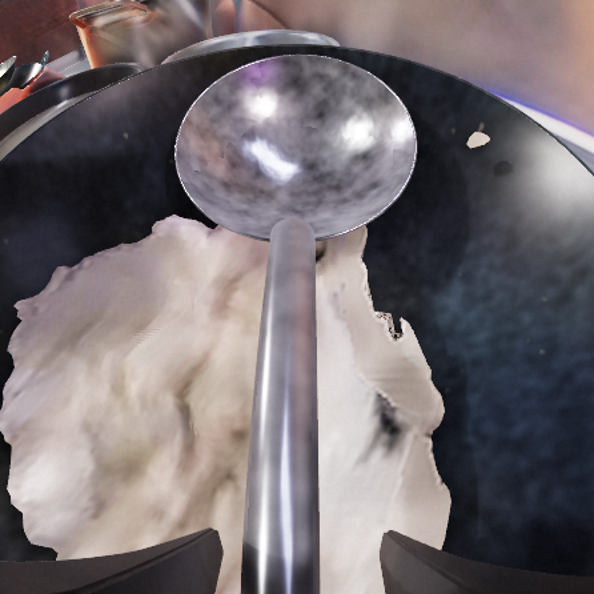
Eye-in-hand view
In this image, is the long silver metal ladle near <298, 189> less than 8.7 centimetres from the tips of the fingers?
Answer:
no
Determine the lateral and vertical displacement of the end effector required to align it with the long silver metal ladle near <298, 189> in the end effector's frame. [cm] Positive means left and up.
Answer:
[0.4, 8.8]
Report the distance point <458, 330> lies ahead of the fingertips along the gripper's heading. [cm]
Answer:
10.9
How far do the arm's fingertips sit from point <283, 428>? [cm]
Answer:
3.3
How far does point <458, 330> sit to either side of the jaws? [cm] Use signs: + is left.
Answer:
-8.0
